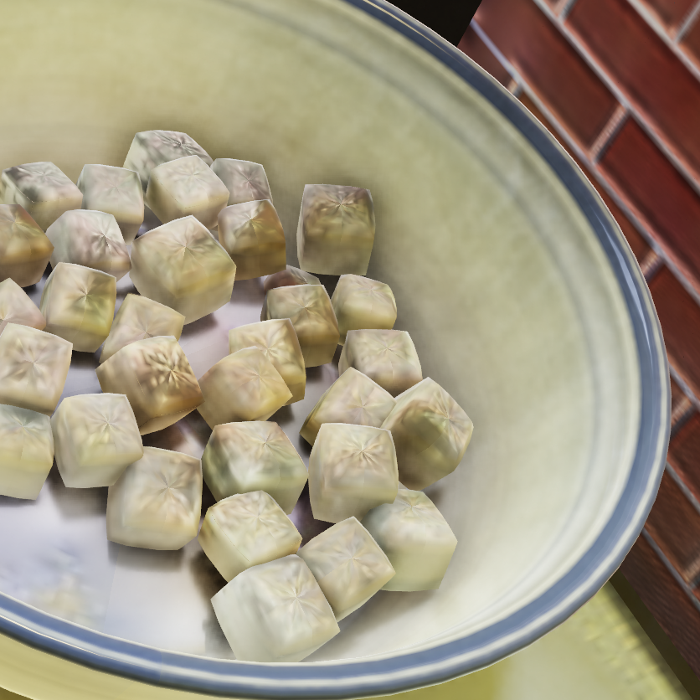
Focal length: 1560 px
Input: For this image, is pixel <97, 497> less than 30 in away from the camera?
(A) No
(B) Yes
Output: (B) Yes
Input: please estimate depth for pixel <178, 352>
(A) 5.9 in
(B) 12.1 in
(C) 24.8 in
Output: (B) 12.1 in
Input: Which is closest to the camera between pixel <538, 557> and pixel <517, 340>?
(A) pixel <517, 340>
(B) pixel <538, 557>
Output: (B) pixel <538, 557>
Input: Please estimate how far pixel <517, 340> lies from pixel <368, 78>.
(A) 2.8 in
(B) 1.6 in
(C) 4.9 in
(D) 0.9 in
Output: (A) 2.8 in
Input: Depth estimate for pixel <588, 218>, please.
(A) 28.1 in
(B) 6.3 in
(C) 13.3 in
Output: (C) 13.3 in
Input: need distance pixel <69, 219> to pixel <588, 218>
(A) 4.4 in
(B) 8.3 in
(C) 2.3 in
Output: (A) 4.4 in
